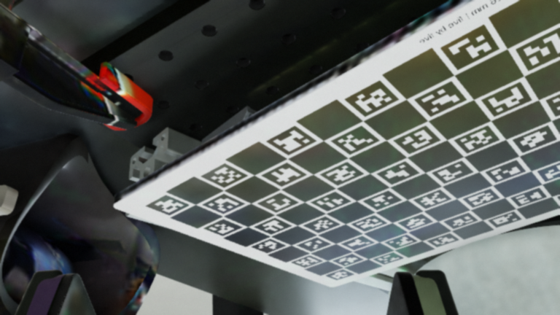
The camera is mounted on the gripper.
From the lens, the spot at pixel (320, 274) is about 36.3 cm away.
The spot at pixel (538, 82) has a depth from the camera of 19.8 cm.
Judging by eye, the spot at pixel (136, 139) is 28.7 cm from the camera.
The nearer to the camera, of the spot at pixel (258, 52) and the spot at pixel (531, 230), is the spot at pixel (258, 52).
Checking the spot at pixel (319, 257) against the spot at pixel (79, 300), the one with less depth is the spot at pixel (79, 300).
